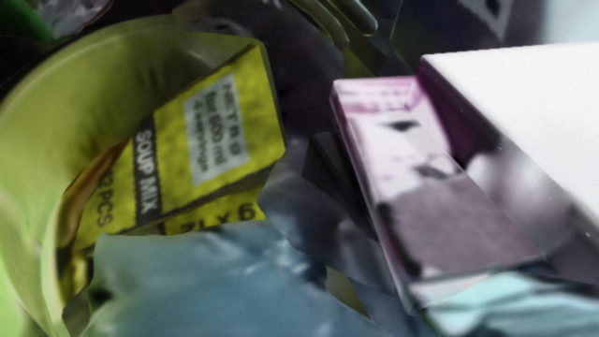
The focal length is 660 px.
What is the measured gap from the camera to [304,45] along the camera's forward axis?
0.32m

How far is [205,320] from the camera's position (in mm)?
181

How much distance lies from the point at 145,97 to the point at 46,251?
0.363 ft

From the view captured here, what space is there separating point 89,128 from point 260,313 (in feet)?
0.72

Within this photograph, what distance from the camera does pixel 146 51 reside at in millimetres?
369

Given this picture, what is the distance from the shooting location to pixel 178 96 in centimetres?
34.4

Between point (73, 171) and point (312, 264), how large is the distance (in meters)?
0.20

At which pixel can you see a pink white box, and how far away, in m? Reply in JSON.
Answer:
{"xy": [434, 238], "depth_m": 0.200}

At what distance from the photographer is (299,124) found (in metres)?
0.29

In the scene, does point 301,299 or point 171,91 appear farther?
point 171,91

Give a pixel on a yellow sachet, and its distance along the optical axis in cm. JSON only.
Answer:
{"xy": [231, 141], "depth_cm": 30.8}

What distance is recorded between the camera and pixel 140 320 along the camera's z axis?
18.7 centimetres

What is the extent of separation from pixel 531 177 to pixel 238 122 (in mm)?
154

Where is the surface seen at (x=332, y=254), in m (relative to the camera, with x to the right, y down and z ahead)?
(0.010, 0.026, 0.204)

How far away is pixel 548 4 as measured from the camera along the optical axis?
0.26 metres

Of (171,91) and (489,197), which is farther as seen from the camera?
(171,91)

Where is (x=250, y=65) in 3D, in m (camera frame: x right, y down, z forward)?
(-0.025, -0.052, 0.332)

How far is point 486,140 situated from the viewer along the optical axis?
0.21m

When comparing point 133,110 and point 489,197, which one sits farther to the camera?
point 133,110
